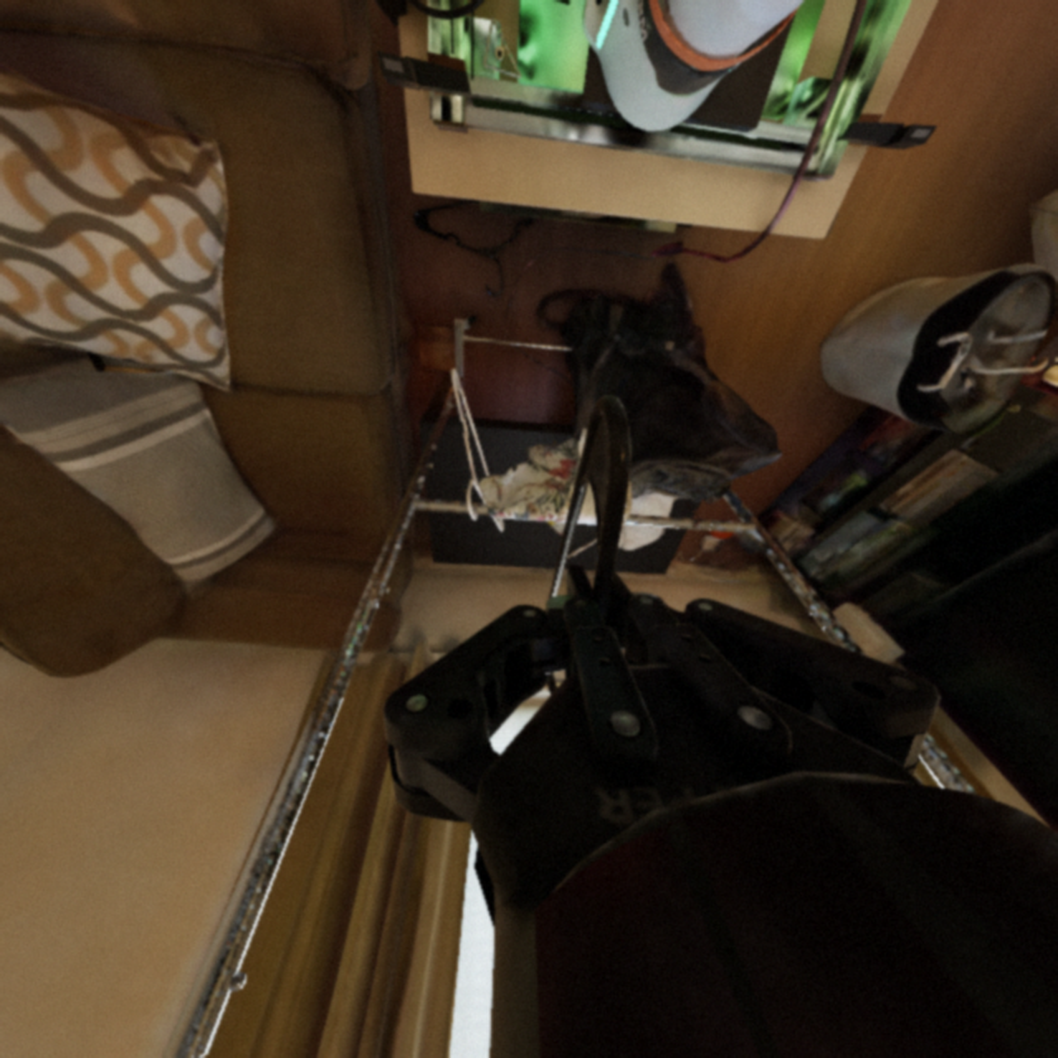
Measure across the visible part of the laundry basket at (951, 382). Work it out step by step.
Actual size ~ 49.1 cm
Opposite edges: (932, 277), (954, 434)
Size in the image = sqrt((954 - 932)**2 + (434 - 277)**2) = 159 px
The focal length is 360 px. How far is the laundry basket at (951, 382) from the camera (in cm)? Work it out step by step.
Distance from the camera = focal length * actual size / size in the image = 360 * 49.1 / 159 = 111.2 cm
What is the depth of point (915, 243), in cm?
112.8
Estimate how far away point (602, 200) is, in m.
0.513
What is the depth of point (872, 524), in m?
1.422
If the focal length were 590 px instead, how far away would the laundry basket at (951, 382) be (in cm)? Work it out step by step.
Distance from the camera = focal length * actual size / size in the image = 590 * 49.1 / 159 = 182.2 cm
